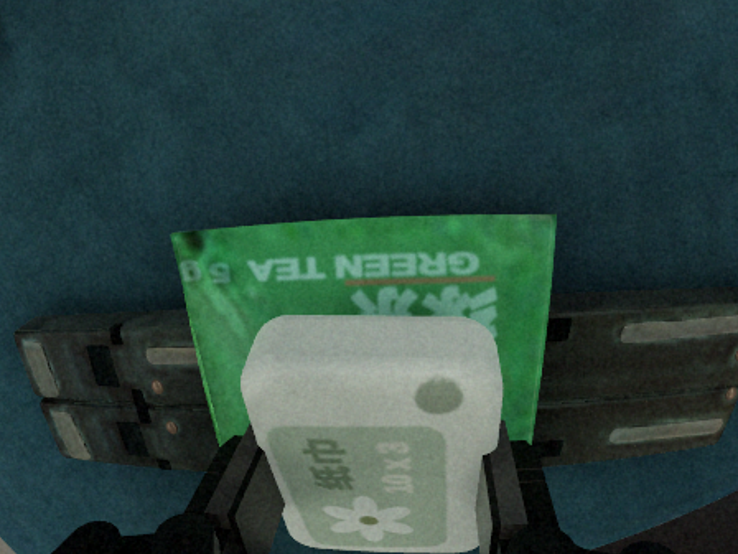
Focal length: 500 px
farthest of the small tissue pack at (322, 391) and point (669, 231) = point (669, 231)
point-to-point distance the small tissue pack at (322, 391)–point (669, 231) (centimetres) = 11.5
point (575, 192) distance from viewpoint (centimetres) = 13.3
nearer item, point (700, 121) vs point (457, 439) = point (457, 439)
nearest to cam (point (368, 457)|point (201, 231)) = point (368, 457)
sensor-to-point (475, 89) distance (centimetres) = 12.7
